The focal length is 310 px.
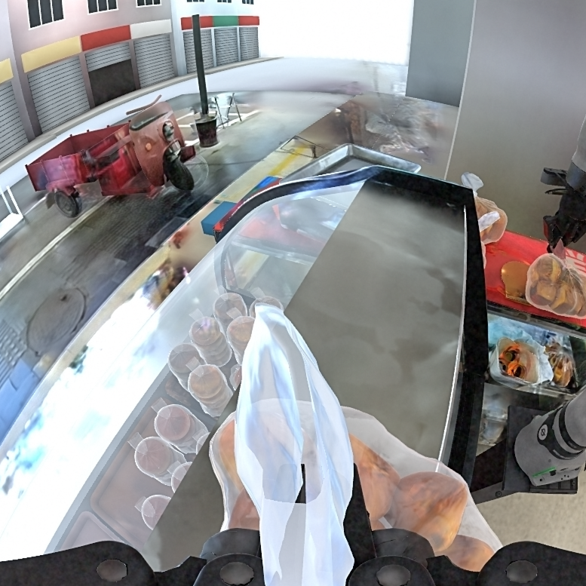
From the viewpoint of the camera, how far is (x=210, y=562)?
3.4 cm

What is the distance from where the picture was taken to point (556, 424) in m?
0.414

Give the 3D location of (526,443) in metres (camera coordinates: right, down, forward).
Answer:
(0.513, 0.351, 0.495)

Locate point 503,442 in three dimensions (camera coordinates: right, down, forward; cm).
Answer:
(58.6, 44.1, 66.4)

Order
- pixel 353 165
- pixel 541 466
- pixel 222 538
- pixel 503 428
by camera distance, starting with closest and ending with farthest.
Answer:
pixel 222 538, pixel 541 466, pixel 353 165, pixel 503 428

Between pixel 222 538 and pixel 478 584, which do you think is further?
pixel 222 538

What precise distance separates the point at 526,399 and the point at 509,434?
639 millimetres

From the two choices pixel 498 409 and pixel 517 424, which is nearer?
pixel 517 424

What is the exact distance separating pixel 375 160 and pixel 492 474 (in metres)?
1.005

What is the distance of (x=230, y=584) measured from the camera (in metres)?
0.029

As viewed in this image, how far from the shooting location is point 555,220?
1.553ft

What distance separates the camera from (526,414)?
1.959 feet

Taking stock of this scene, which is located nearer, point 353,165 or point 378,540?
point 378,540

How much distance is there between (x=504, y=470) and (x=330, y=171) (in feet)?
2.980

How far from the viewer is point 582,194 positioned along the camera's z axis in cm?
36.3

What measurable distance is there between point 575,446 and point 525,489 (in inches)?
7.86

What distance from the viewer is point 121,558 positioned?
0.030 meters

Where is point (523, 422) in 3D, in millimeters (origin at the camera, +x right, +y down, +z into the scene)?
(575, 345, 585)

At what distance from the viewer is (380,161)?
2.754 feet

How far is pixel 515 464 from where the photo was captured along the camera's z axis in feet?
1.697

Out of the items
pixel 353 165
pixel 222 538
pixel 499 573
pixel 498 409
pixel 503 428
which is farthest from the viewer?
pixel 503 428

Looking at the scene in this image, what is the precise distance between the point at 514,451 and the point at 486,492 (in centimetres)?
31.1

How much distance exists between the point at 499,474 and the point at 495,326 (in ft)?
1.672
